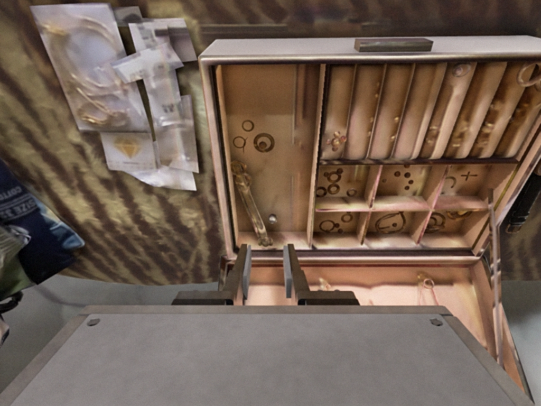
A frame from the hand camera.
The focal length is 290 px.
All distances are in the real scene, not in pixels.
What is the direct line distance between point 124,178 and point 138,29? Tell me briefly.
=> That's roughly 122 millimeters.
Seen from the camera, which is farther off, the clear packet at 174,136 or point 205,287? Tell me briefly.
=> Point 205,287, it's more distant.
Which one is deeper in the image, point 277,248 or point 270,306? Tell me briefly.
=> Point 277,248, by depth.
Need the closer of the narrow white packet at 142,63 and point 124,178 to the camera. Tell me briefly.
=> The closer one is the narrow white packet at 142,63.
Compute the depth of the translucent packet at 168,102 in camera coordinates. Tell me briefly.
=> Looks like 208 millimeters.
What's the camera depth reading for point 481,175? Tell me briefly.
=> 213 millimeters.
